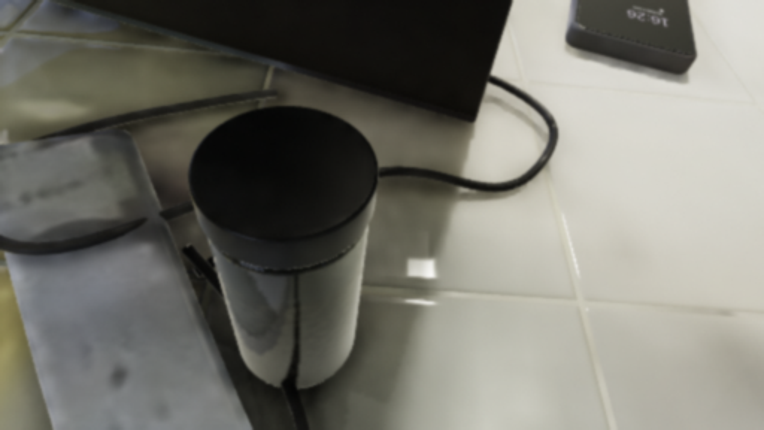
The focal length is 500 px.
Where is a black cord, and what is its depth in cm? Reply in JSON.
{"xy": [188, 108], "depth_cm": 25.9}
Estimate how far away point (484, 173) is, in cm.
25.4
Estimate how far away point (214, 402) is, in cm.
14.8
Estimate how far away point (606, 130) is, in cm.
28.6
